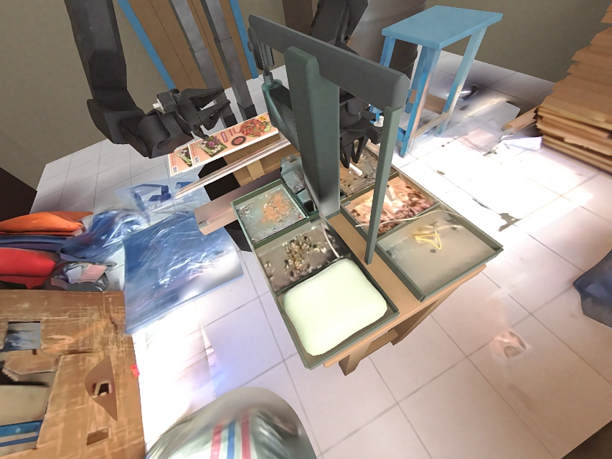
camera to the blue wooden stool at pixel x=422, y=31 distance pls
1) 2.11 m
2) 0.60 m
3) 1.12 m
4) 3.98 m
3
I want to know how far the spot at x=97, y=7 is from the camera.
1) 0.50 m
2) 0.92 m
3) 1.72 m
1
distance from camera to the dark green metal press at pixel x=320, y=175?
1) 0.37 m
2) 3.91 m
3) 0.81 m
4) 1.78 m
1
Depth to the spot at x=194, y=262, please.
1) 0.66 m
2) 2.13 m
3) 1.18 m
3
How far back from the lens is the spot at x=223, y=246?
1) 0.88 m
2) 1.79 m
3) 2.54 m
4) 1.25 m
4
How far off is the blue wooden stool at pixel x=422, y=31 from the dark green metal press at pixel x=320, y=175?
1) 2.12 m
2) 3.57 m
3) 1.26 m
3
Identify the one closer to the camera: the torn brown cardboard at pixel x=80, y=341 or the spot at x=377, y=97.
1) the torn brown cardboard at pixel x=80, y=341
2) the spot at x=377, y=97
2
